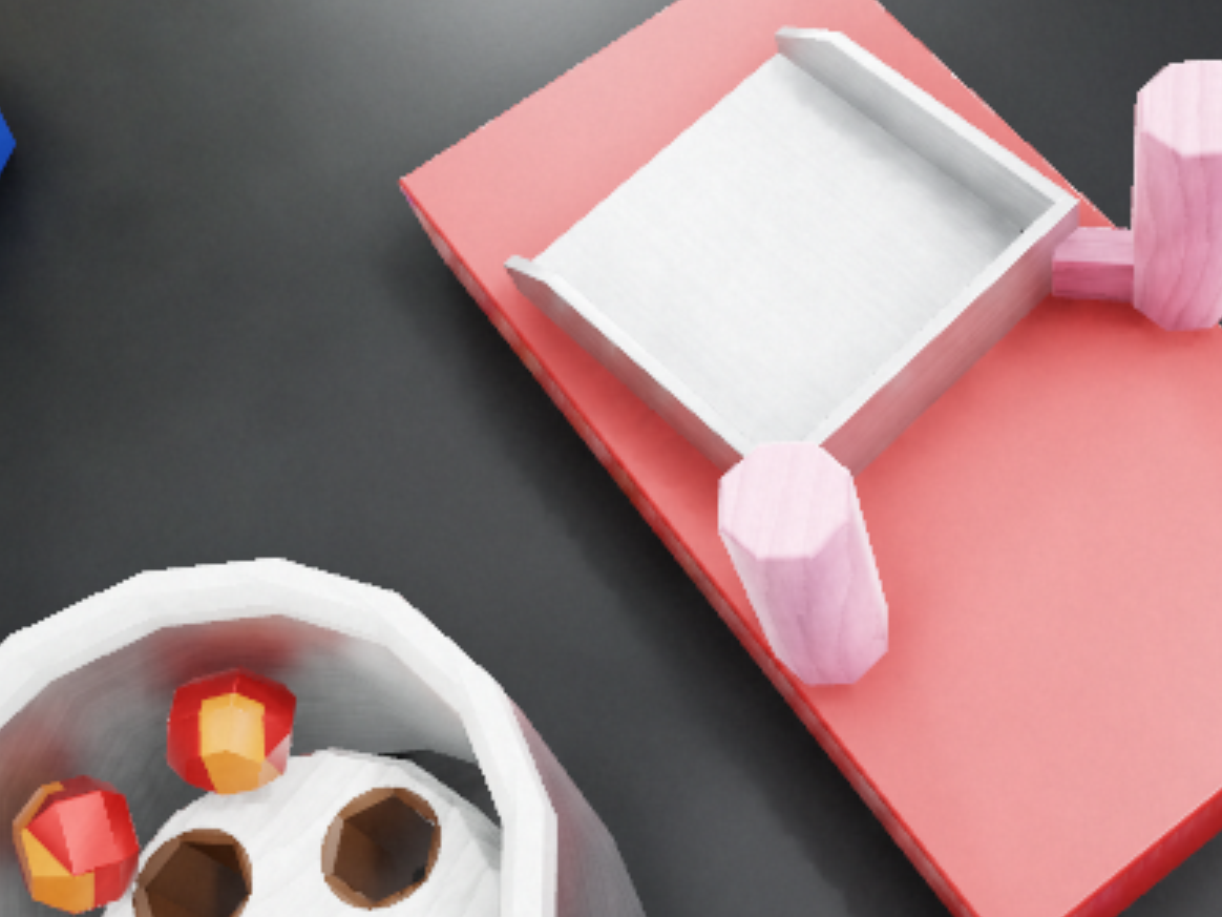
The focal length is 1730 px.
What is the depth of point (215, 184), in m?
0.311
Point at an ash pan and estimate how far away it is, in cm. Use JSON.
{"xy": [889, 266], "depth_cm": 25.4}
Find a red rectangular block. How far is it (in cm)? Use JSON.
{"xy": [1122, 530], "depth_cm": 23.3}
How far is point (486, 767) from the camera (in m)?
0.188
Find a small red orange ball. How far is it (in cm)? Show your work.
Position in the image: (77, 852)
Edge pixels: (58, 781), (92, 907)
Size in the image = √((92 − 58)² + (907 − 781)²) = 131 px
Physical size ≈ 1.6 cm
Distance = focal length × physical size / size in the image = 1730 × 1.6 / 131 = 21.1 cm
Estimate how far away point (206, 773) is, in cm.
21.1
